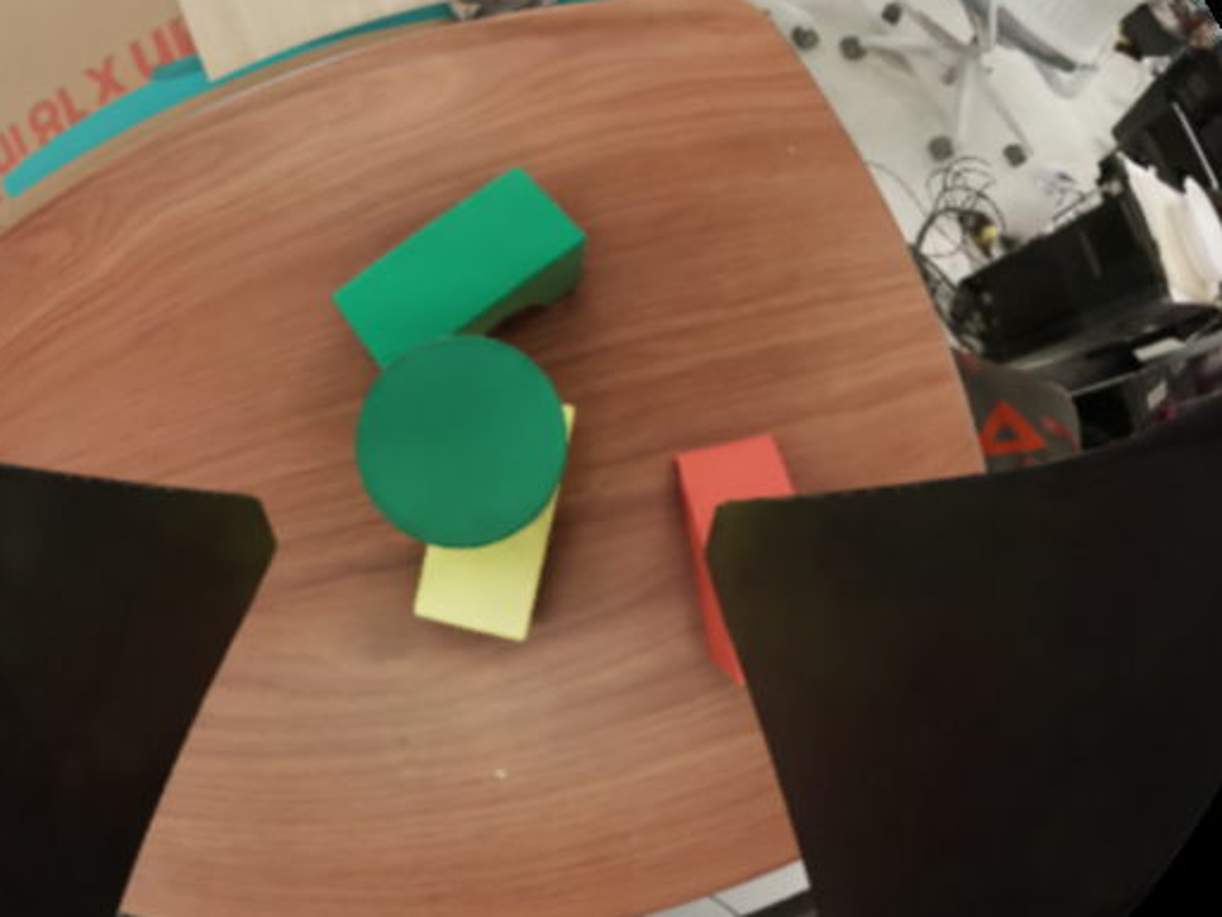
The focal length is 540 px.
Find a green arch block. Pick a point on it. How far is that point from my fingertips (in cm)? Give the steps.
Where the fingertips would meet: at (480, 530), depth ≈ 8.3 cm
Green arch block: at (525, 234), depth ≈ 12.9 cm
Ahead = object depth - fingertip depth = 12.9 - 8.3 = 4.6 cm
Right of the fingertips ≈ 0.6 cm
Down from the fingertips ≈ -6.2 cm
Total distance = √(ahead² + right² + down²) = √(4.6² + 0.6² + (-6.2)²) = 7.7 cm
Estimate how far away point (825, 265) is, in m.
0.159
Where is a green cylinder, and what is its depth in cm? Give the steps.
Position in the image: (487, 422)
Edge pixels: (460, 335), (460, 549)
Size in pixels = 549 - 335 = 214 px
Actual size ≈ 2.9 cm
Distance = focal length × actual size / size in pixels = 540 × 2.9 / 214 = 7.3 cm
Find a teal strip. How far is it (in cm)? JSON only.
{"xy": [84, 132], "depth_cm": 19.3}
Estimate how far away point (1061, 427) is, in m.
0.538
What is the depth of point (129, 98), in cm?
19.2
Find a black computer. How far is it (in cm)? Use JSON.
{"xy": [1104, 260], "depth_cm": 52.3}
